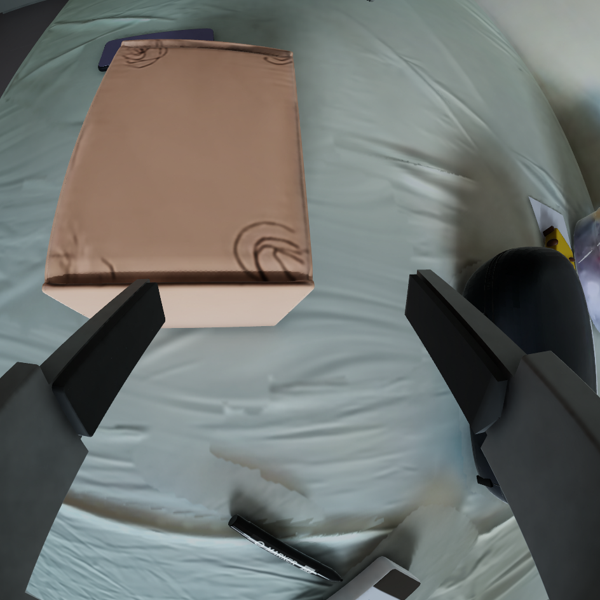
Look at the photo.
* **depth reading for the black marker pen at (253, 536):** 203 mm.
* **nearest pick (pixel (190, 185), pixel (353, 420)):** Pixel (190, 185).
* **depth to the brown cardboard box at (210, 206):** 150 mm.
